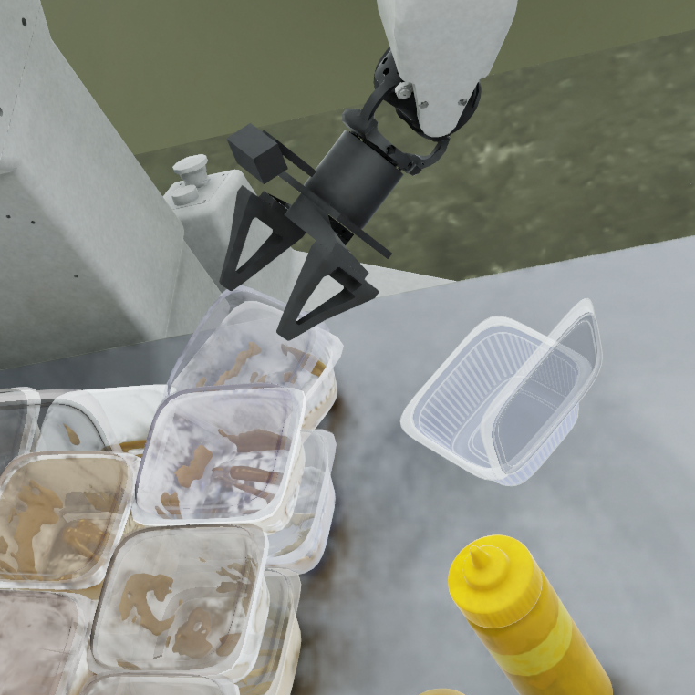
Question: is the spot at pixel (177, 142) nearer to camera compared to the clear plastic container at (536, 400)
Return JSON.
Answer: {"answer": false}

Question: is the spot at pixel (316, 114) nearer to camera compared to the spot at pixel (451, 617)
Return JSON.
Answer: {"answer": false}

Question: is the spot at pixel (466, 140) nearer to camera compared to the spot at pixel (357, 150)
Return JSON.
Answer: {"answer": false}

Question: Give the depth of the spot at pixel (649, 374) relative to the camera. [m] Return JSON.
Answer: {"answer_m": 1.45}

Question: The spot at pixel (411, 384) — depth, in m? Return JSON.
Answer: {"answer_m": 1.54}

